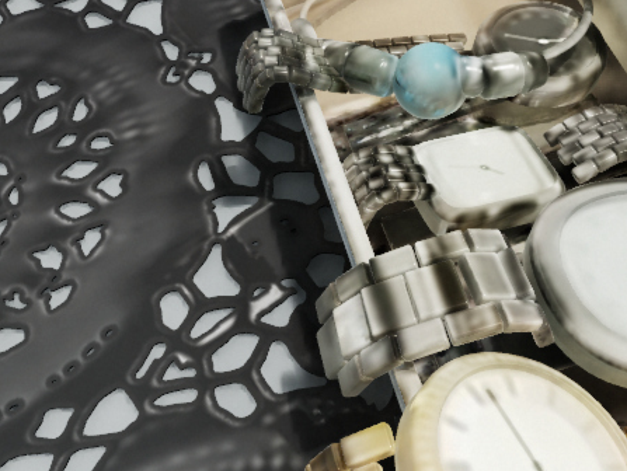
**Estimate depth: the beaded bracelet @ [422, 86]. (Unit: metres) A rough figure will do.**
The beaded bracelet @ [422, 86] sits about 0.16m away.

**From the camera, how far is the spot at pixel [375, 466]? (Unit: metres) A rough figure will do.**
About 0.12m from the camera.

**Range to the dark grey lace mat @ [164, 460]? (Unit: metres) A rough figure will do.**
I'd estimate 0.17m.

**Which is closer to the camera if you compare the spot at pixel [58, 450] and the round silver watch @ [615, 243]?**
the round silver watch @ [615, 243]

**Kindly provide the distance between the spot at pixel [407, 118] and the round silver watch @ [615, 243]. (Unit: metres) A rough figure will do.**
0.06m or so.

**How much is the distance from the beaded bracelet @ [422, 86] to the spot at pixel [58, 450]? (Unit: metres) A rough figure will do.**
Estimated: 0.10m.

**What is the depth value of the spot at pixel [546, 370]? (Unit: metres) A rough figure will do.**
It's about 0.13m away.

**The spot at pixel [396, 62] and the dark grey lace mat @ [164, 460]: distance? (Unit: metres) A rough figure will do.**
Close to 0.08m.

